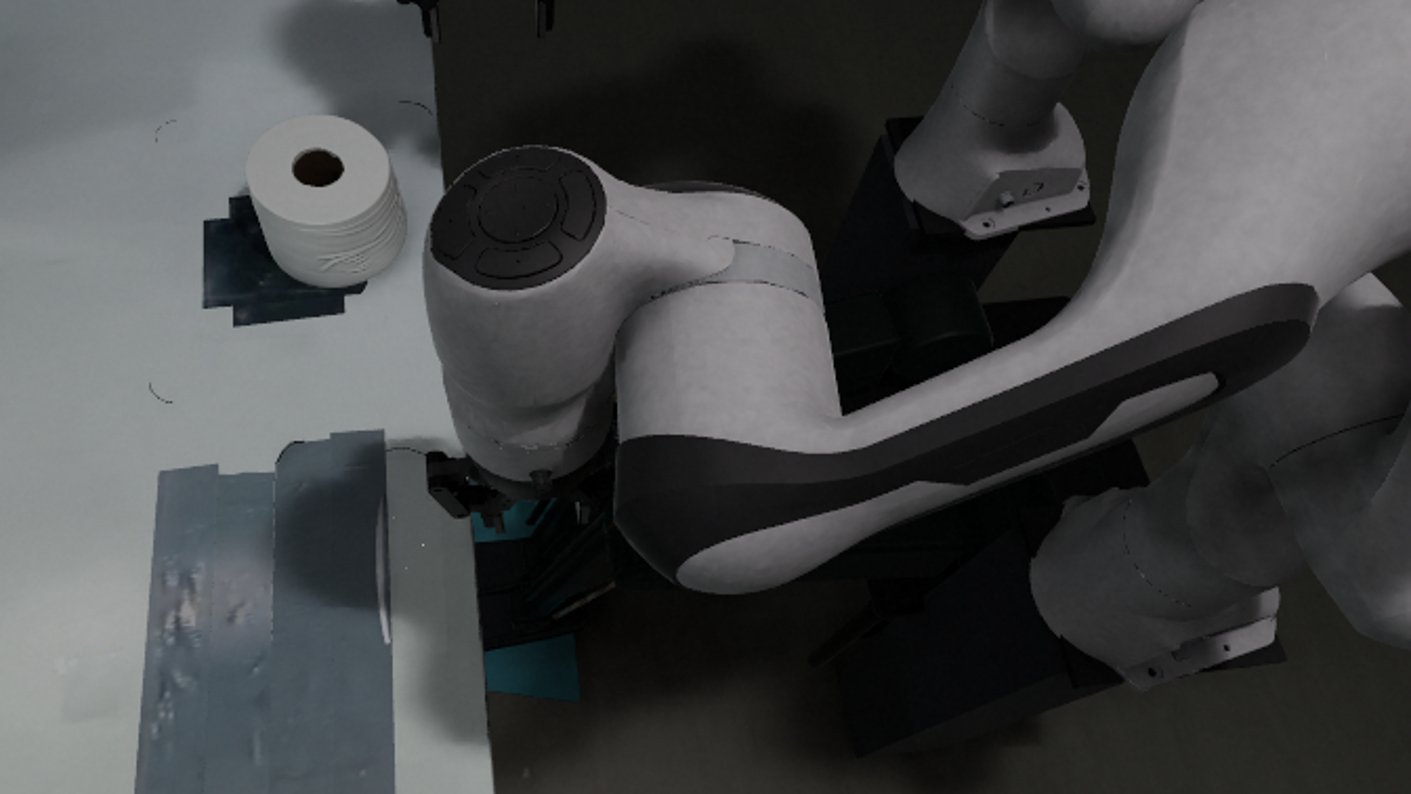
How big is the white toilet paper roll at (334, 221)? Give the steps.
True span ≈ 16.6 cm
Opposite edges: (299, 115), (355, 283)
Span in pixels = sqrt((355 - 299)^2 + (283 - 115)^2) = 177 px
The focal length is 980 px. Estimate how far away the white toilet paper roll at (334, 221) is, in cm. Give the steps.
Depth = focal length * true span / span in pixels = 980 * 16.6 / 177 = 91.9 cm
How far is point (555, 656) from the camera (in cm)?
153.3
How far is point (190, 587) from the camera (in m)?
0.83
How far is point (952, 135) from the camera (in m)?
1.04
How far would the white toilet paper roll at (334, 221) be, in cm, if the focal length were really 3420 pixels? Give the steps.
Depth = focal length * true span / span in pixels = 3420 * 16.6 / 177 = 320.7 cm
